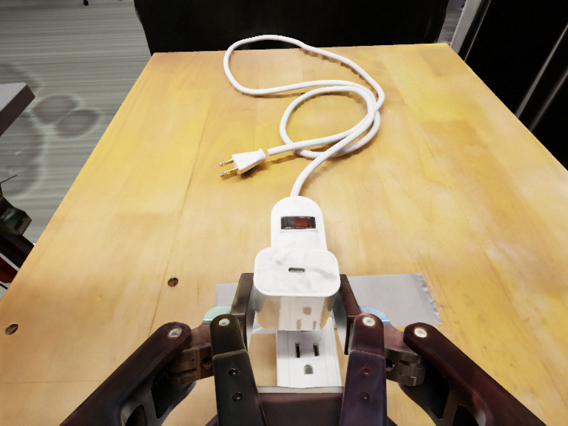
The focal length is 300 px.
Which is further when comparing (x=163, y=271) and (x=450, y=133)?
(x=450, y=133)

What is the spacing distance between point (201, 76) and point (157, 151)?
21.4 centimetres

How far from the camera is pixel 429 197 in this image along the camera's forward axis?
336mm

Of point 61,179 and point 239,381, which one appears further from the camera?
point 61,179

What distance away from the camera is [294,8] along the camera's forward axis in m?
0.59

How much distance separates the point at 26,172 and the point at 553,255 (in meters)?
2.01

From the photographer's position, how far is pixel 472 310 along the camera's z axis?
0.824 ft

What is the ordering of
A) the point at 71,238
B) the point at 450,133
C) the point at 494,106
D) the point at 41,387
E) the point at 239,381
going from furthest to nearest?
the point at 494,106 > the point at 450,133 > the point at 71,238 > the point at 41,387 > the point at 239,381

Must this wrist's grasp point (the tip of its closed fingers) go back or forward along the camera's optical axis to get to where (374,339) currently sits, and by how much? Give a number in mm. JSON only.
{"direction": "back", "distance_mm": 58}

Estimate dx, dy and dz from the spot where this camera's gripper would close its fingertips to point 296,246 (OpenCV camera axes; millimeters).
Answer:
(6, -12, 94)

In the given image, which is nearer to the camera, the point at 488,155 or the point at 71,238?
the point at 71,238

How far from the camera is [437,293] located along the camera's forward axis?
0.26m

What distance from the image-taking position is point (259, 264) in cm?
14.9

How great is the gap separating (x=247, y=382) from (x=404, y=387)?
2.72 inches

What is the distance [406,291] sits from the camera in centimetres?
26.4

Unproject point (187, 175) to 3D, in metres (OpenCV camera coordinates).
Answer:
(-0.119, -0.046, 0.369)

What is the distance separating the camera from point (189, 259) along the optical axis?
0.29m

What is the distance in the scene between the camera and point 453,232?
0.30 metres

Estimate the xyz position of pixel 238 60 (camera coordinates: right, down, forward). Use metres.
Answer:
(-0.088, -0.296, 0.580)

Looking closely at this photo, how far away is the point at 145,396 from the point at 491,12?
71.4cm

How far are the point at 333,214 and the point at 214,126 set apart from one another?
9.08 inches

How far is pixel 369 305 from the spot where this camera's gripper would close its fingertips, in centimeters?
11.6

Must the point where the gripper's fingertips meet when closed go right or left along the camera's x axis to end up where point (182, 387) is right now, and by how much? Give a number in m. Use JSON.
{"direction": "left", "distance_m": 0.046}

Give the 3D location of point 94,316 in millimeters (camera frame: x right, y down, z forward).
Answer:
(-162, 89, 255)

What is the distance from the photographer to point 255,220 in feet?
1.05

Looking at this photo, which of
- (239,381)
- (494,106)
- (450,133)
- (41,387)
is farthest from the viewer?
(494,106)

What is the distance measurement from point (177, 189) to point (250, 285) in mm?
238
